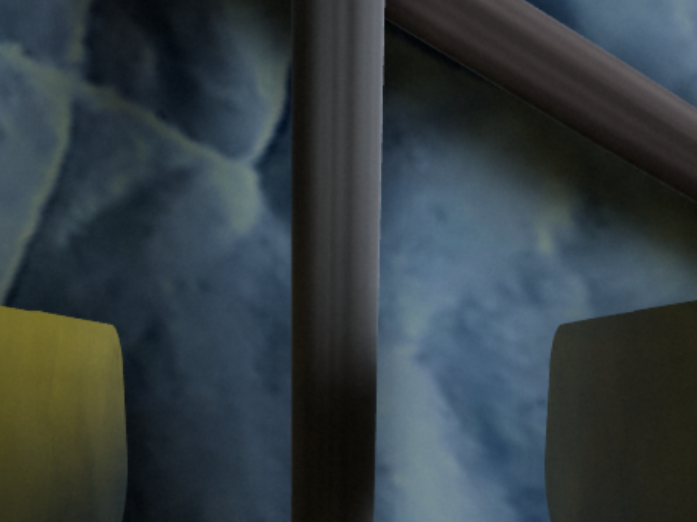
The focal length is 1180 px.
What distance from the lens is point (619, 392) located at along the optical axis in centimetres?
7.3

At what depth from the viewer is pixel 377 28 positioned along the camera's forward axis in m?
0.084

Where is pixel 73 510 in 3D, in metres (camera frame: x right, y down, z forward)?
(-0.018, 0.016, 0.077)

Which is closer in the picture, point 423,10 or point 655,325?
point 655,325

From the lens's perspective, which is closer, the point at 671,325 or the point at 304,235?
the point at 671,325

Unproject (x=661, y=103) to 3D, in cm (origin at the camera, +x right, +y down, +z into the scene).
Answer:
(2.4, -1.2, 9.1)

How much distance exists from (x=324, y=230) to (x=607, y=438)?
0.084ft

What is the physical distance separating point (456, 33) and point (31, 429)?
44 mm

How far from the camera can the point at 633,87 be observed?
0.091 m

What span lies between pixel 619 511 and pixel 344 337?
0.085ft

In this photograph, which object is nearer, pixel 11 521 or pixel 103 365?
pixel 11 521

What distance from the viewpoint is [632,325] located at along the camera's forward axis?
70 mm

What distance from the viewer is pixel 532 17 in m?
0.090

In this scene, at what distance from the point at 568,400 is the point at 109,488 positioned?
0.112ft

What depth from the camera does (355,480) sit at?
95 millimetres

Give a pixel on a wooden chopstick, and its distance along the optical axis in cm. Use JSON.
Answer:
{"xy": [610, 106], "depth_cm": 9.1}

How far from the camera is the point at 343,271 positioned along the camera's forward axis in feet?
0.291

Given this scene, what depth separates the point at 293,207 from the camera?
0.290ft
